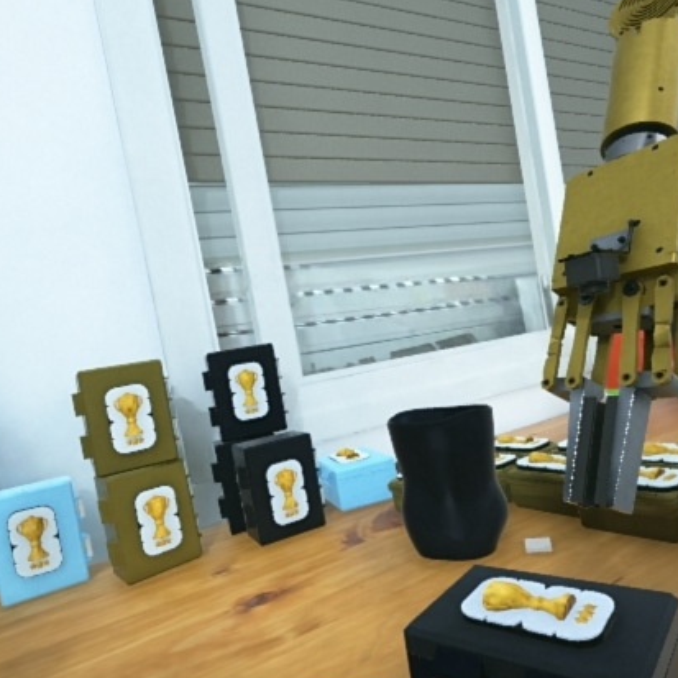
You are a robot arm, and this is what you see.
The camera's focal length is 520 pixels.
Q: I want to know how far pixel 260,471 is from the camera. In m, please. A rough figure will do.
A: 0.61m
Q: Say how far pixel 675,181 is from the olive box at 117,411. In m, please. A rough figure will do.
A: 0.54m
Q: What's the z-distance of pixel 294,503 from the camera? In m, please. A rough figure will do.
A: 0.61m
Q: In this picture, how far from the camera is the black container at 439,490? In m, please. A rough figure will do.
A: 0.48m
Q: Taking 0.3m as the threshold, is the light blue box at 15,516 beyond it from the camera? (Y/N)
A: Y
Q: What's the range from the camera to pixel 247,471? In m, please. A rough figure will do.
A: 0.60m
Q: Please compute the straight-line distance between the light blue box at 15,516 and the black container at 439,490. In m, please. A rough figure will do.
A: 0.46m
